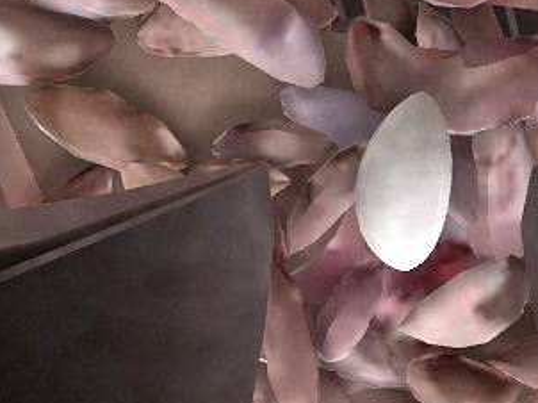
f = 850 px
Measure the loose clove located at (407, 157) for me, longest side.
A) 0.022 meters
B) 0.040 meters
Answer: A)
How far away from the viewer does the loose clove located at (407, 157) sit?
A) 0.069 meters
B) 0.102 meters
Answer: B)
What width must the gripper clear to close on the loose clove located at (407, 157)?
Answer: 0.012 meters
